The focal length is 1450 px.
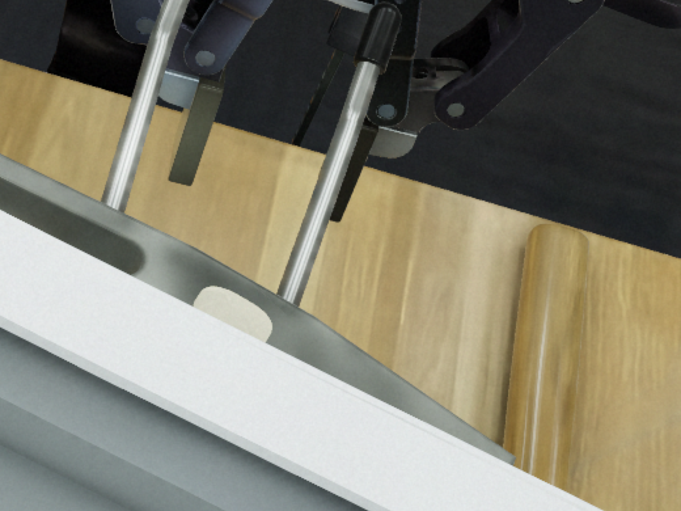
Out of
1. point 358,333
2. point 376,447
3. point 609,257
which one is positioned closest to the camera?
point 376,447

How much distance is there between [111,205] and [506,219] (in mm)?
447

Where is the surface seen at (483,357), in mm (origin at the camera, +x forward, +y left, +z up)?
(644, -63, -45)

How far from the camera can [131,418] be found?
157 millimetres

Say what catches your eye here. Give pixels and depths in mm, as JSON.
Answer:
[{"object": "hammer", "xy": [528, 413], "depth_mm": 611}]

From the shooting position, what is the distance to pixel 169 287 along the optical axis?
0.755 feet

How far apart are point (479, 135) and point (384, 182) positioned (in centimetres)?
99.9

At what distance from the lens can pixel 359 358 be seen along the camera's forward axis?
234 mm

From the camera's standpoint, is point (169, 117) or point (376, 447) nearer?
point (376, 447)

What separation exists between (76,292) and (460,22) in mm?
1613

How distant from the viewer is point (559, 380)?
0.622 meters

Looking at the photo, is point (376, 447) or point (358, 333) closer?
point (376, 447)

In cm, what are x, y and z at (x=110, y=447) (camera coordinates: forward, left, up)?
(15.5, 2.4, -2.0)

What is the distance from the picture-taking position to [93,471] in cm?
16.0

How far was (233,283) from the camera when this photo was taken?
0.767 ft

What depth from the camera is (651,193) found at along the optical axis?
5.535 feet

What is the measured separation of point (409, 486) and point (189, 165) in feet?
0.899

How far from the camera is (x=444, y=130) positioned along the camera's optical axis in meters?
1.647
